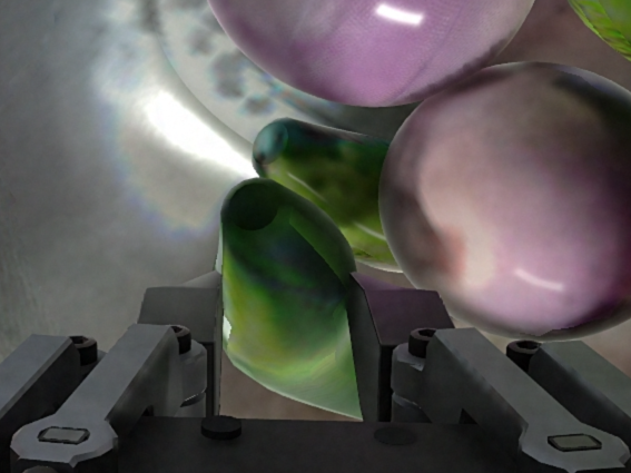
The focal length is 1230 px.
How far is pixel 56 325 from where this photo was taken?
37.7 centimetres

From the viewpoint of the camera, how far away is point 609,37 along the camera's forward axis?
28.6cm

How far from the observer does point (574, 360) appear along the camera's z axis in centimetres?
15.1

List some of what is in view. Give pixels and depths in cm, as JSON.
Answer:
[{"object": "round vegetable", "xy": [522, 153], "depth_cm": 30.0}]

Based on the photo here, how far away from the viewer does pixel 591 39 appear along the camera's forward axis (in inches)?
13.54

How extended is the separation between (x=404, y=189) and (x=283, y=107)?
0.08 metres

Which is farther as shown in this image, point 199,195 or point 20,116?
point 199,195

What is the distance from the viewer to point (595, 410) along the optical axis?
0.468ft

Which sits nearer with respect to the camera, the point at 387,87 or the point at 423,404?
the point at 423,404

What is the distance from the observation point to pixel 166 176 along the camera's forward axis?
0.40 meters

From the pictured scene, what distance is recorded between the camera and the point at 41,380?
143 millimetres

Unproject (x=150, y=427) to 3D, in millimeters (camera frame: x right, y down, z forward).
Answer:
(-19, 22, 143)

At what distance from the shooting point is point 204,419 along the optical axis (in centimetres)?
14.4

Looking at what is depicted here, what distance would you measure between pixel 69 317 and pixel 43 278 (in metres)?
0.02

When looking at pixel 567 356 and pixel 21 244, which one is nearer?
pixel 567 356

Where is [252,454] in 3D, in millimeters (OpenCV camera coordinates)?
(-7, 24, 138)

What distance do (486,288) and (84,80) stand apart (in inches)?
5.17
